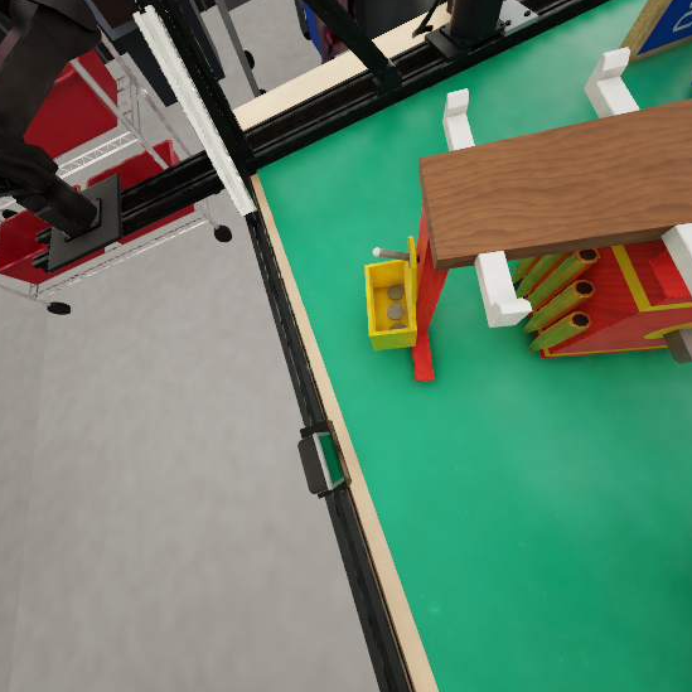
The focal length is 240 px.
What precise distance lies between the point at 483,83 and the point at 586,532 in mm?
529

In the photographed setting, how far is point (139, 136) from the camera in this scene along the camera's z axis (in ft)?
3.373

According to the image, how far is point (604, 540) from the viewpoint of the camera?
162mm

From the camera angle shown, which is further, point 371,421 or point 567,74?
point 567,74

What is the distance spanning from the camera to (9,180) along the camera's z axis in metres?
0.294

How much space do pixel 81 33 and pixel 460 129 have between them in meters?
0.585

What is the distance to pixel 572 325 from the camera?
0.527 feet

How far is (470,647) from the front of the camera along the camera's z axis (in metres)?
0.154

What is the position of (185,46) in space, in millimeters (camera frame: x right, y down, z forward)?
(-166, -308, 268)

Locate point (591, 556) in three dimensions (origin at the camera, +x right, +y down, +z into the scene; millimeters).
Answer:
(178, 155, 160)

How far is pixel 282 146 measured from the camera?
14.45 inches

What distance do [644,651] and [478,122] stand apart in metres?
0.520

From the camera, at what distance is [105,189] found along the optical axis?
1.329 ft

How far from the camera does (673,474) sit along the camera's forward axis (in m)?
0.168

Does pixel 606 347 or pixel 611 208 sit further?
pixel 606 347

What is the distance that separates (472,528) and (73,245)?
2.046ft

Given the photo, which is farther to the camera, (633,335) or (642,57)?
(642,57)
